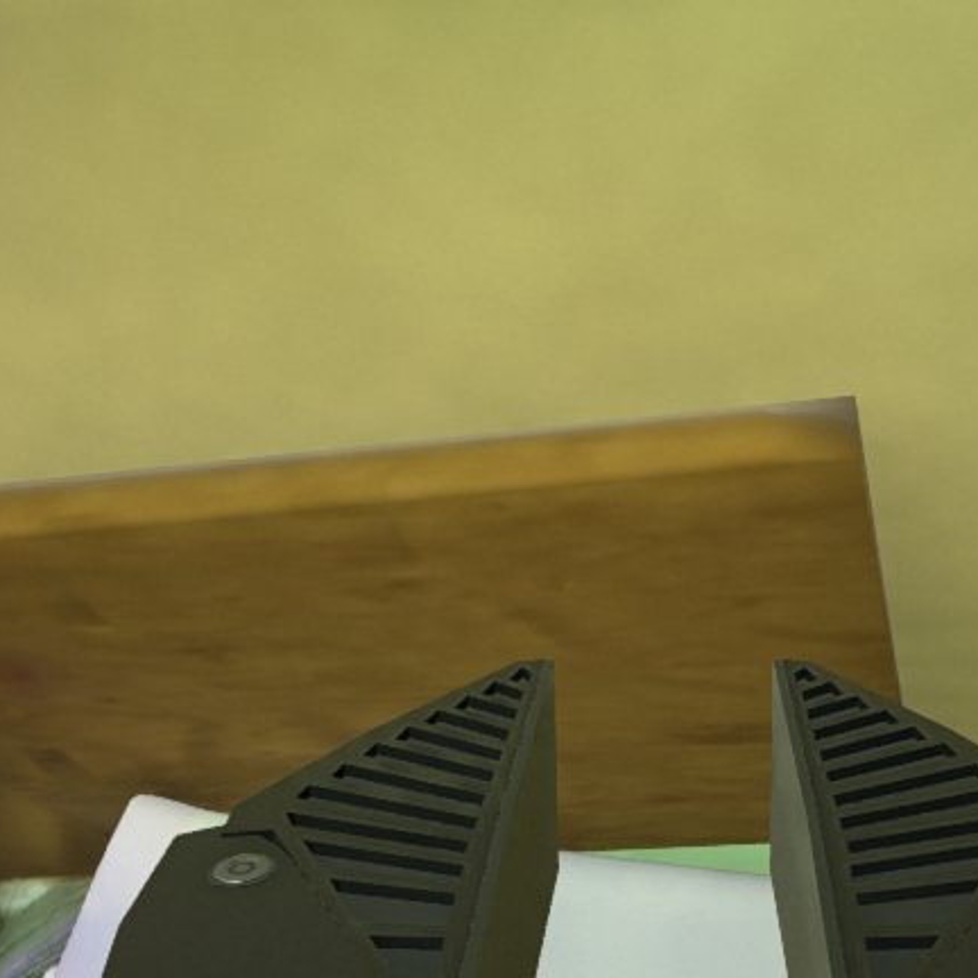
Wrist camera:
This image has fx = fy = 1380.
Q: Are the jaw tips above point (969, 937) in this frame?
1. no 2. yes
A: 2. yes
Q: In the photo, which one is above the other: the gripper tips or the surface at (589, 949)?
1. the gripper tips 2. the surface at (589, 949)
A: 1. the gripper tips
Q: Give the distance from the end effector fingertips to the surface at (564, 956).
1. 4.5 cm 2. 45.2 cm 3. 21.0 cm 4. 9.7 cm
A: 3. 21.0 cm
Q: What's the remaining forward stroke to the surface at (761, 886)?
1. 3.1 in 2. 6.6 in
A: 2. 6.6 in
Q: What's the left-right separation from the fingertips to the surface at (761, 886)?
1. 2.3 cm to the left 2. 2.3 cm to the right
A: 2. 2.3 cm to the right
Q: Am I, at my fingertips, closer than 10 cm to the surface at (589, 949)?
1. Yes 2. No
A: 2. No
